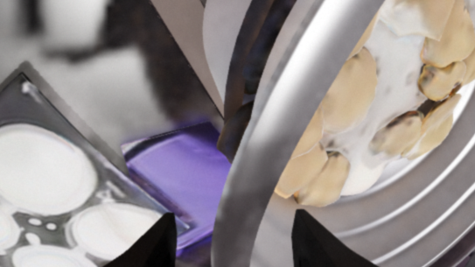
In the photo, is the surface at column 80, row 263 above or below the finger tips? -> Below.
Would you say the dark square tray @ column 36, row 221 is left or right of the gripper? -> Left.
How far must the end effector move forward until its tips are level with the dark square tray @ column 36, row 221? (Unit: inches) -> 6.1in.
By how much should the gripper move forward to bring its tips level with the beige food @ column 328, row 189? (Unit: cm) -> 11.5cm.
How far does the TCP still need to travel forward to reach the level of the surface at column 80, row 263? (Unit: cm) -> 18.4cm.
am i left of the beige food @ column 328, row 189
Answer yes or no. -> Yes.
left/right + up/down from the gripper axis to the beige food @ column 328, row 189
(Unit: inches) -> Right: 3.1in and down: 3.0in.
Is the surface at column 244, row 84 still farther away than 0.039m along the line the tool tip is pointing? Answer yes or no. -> Yes.
